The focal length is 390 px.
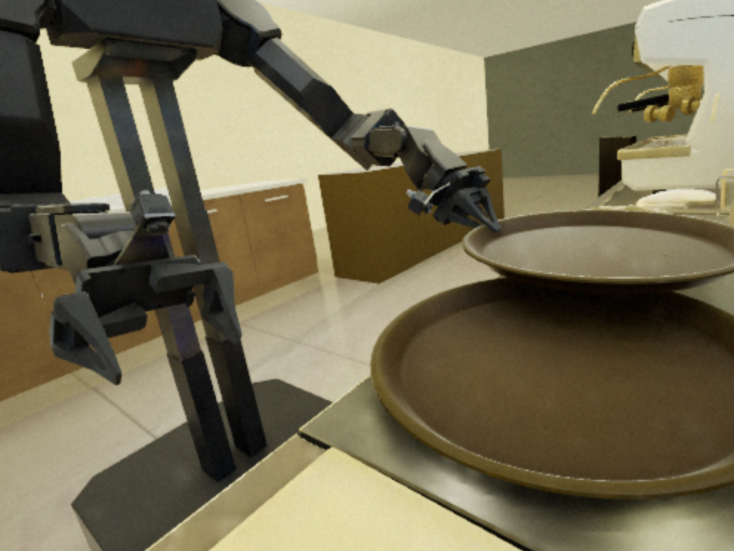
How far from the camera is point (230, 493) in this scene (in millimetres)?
289

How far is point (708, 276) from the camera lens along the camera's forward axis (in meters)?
0.317

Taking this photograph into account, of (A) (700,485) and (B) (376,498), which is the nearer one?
(A) (700,485)

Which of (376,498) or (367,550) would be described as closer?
(367,550)

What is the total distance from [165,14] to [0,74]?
0.279 m

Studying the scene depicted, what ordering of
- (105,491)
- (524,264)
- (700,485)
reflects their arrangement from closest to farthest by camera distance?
(700,485) → (524,264) → (105,491)

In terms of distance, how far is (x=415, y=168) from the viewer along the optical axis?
667 millimetres

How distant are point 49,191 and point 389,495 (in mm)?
745

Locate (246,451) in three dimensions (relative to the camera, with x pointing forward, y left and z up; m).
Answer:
(1.167, 0.312, -0.475)

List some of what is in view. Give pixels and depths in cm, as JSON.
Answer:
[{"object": "brown round tray", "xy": [515, 252], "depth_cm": 52.3}]

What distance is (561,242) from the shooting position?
0.541 metres

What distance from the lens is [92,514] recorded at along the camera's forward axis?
42.69 inches

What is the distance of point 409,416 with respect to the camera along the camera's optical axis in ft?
0.937

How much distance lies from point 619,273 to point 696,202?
2.135ft

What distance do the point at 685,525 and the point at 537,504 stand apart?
0.077 m

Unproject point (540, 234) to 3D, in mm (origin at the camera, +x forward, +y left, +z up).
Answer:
(593, -284, 67)

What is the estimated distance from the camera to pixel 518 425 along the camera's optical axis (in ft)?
0.933

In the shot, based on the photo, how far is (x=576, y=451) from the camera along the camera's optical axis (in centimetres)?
25.2
